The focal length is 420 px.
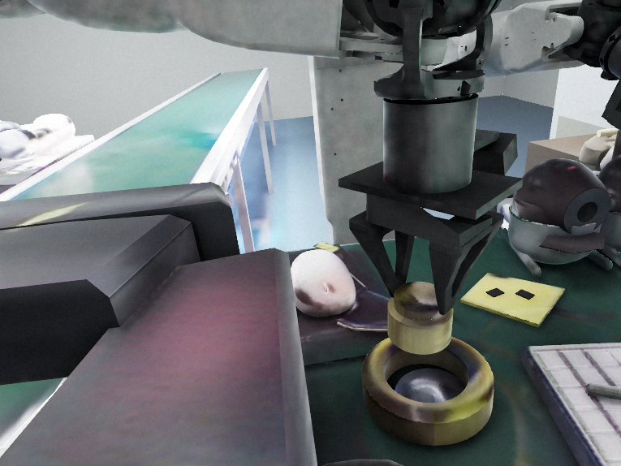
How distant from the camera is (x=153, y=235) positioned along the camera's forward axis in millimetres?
237

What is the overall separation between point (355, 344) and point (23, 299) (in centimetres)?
27.4

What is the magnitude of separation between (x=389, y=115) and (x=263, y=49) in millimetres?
88

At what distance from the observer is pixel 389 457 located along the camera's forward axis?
28.8 cm

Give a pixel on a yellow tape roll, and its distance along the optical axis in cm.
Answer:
[448,427], 28.2 cm

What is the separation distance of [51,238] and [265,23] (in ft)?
0.579

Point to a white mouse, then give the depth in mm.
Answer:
(318, 291), 439 mm

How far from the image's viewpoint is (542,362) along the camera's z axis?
0.331 meters

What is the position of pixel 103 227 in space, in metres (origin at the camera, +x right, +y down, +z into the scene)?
(-0.123, -0.003, 0.249)

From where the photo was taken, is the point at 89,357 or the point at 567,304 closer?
the point at 89,357

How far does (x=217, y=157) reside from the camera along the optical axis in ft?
3.816

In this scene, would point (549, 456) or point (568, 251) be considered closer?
point (549, 456)

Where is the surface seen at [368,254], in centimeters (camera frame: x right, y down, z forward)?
(4.4, 1.6, 31.2)

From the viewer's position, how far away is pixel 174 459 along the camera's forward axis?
0.432ft

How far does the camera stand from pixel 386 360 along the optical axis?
34.3 centimetres

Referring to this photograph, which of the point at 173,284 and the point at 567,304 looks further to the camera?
the point at 567,304

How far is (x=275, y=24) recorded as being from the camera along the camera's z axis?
24.5 cm

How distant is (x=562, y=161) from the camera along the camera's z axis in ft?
1.502
